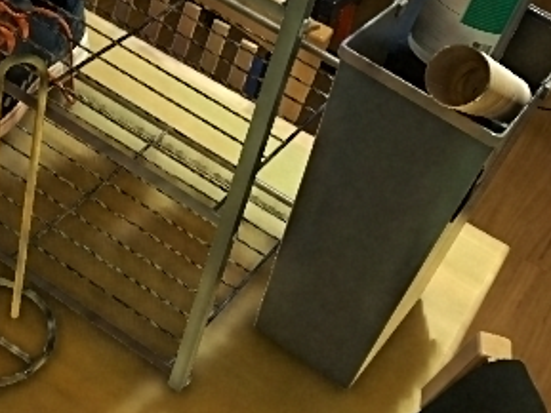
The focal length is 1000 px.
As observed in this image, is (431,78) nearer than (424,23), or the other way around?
(431,78)

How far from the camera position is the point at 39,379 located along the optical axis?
905mm

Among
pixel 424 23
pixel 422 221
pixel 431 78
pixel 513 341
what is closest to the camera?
pixel 431 78

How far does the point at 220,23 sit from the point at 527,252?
1.337m

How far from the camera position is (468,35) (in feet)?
2.825

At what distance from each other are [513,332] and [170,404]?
4.746 feet

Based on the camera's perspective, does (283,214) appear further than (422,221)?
Yes

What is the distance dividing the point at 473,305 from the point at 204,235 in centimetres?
31.1

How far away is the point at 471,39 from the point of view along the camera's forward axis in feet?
2.830

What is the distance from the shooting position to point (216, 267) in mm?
824

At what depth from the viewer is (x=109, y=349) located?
951 millimetres

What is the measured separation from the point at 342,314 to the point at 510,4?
1.031ft

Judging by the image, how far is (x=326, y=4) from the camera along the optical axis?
154.8 centimetres

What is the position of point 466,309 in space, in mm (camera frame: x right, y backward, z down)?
(212, -1122, 115)

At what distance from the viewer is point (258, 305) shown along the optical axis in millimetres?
1043

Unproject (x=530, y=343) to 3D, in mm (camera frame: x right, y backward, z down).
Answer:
(560, -2214, 301)

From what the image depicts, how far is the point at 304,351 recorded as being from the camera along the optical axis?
3.254ft
